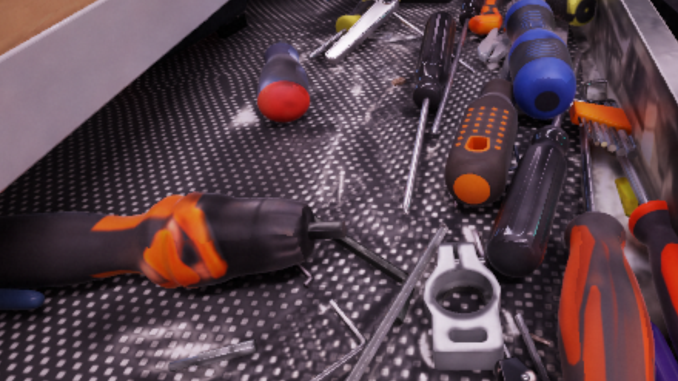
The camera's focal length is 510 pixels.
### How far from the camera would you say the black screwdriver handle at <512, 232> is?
205mm

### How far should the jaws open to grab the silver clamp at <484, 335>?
28mm

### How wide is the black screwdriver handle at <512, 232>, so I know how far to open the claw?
24mm

